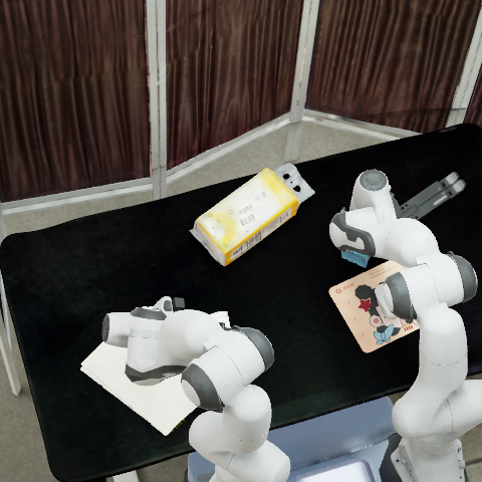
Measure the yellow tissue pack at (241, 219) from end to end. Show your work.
True size ~ 33.7 cm
Edge pixels: (205, 247), (300, 175)
Size in the image = sqrt((300 - 205)**2 + (247 - 175)**2) = 119 px
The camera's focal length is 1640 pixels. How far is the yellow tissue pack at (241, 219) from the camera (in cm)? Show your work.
Depth = focal length * true size / size in the image = 1640 * 33.7 / 119 = 464.4 cm
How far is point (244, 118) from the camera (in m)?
4.99
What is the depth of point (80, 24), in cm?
418.0
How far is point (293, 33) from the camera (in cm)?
473.2
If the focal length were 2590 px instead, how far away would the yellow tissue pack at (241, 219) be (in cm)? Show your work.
Depth = focal length * true size / size in the image = 2590 * 33.7 / 119 = 733.5 cm
